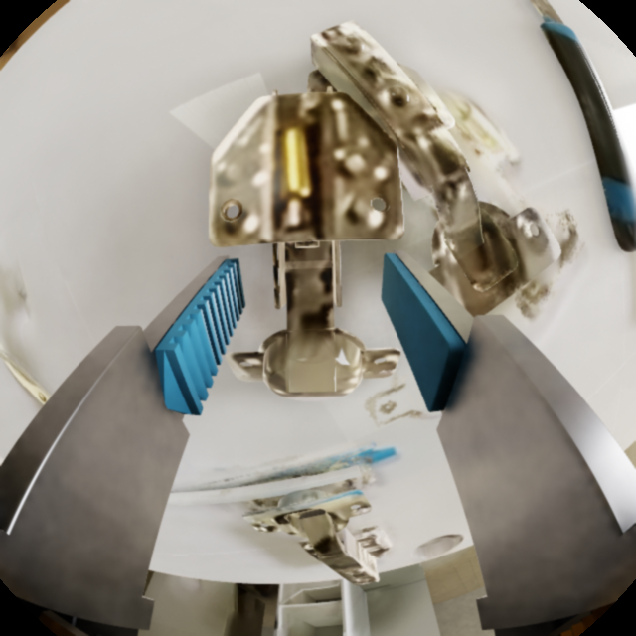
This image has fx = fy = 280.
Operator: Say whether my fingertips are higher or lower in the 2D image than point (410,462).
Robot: Higher
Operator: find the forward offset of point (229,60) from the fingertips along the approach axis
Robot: 4 centimetres
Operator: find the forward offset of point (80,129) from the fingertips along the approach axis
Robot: 4 centimetres
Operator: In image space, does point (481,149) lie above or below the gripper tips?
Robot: Above
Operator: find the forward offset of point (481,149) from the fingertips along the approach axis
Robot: 3 centimetres
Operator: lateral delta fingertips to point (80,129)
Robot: Left: 12 centimetres
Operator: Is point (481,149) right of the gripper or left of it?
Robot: Right
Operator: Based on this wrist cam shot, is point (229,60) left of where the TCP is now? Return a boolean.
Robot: True
